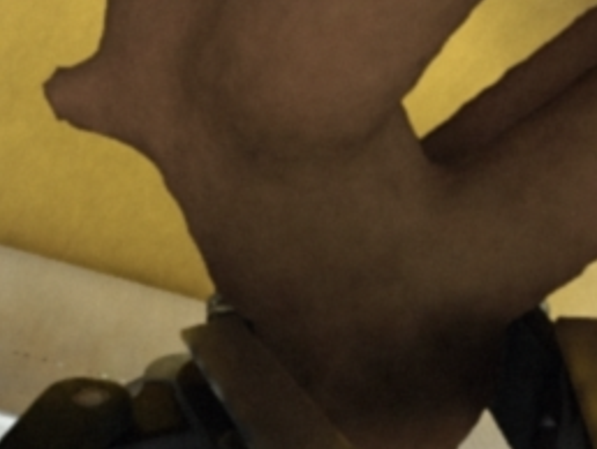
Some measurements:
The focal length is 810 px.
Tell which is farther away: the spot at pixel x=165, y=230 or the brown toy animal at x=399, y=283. The spot at pixel x=165, y=230
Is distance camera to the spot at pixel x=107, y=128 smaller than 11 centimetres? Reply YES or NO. NO
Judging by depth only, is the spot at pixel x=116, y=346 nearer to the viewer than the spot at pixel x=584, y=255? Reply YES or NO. NO
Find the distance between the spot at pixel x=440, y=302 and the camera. 13.7 centimetres
